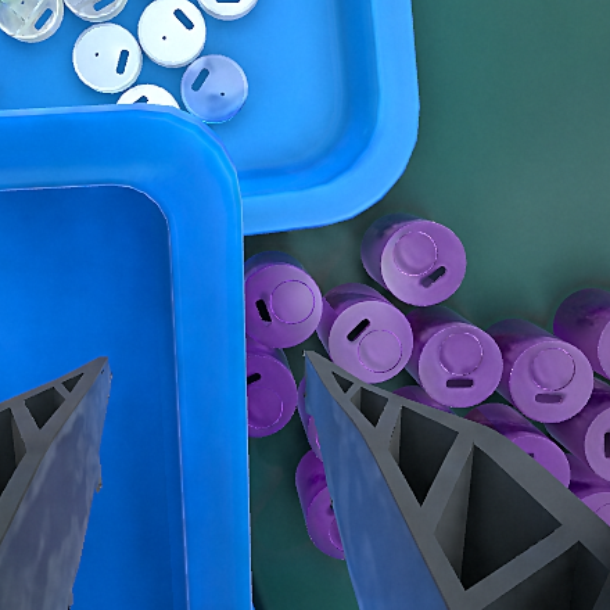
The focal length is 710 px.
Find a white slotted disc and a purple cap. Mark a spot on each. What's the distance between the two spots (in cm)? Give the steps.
White slotted disc: pixel (114, 40), depth: about 23.8 cm
Purple cap: pixel (415, 266), depth: about 22.5 cm
Gap across the image: about 12.3 cm
Depth gap = 23.8 - 22.5 = 1.3 cm
Straight-line distance = sqrt(gap across the image^2 + depth gap^2) = sqrt(12.3^2 + 1.3^2) = 12.4 cm
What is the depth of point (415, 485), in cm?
9.0
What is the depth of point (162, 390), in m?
0.179
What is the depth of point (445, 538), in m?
0.070
